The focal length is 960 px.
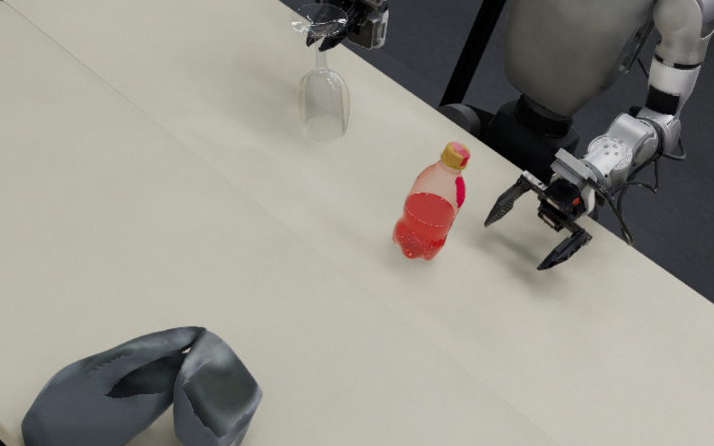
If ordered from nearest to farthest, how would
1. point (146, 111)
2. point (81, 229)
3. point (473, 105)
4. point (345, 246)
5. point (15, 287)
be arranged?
1. point (15, 287)
2. point (81, 229)
3. point (345, 246)
4. point (146, 111)
5. point (473, 105)

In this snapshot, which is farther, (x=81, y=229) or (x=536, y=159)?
(x=536, y=159)

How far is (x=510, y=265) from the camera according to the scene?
1.194 m

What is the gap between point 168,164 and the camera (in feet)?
3.763

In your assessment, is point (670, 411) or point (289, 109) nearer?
point (670, 411)

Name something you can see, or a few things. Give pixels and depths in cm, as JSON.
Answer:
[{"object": "wine glass", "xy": [326, 102], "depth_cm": 120.9}, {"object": "bottle", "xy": [434, 208], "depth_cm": 108.3}, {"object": "gray glasses case", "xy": [107, 418], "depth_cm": 79.6}]

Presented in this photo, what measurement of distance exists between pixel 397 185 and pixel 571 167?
0.243 metres

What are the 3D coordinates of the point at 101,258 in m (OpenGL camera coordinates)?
(-0.262, -0.037, -1.002)

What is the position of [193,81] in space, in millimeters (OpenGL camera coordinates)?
(-218, 190, -1292)

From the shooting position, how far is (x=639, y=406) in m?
1.069

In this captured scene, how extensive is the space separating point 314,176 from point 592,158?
0.353 m

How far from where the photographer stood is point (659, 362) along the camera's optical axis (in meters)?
1.137

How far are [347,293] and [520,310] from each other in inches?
8.59

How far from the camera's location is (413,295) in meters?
1.099

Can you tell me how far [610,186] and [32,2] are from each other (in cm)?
81.0

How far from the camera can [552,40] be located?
1.368m

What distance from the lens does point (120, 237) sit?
1.032 meters

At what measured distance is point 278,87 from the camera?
134.3 centimetres
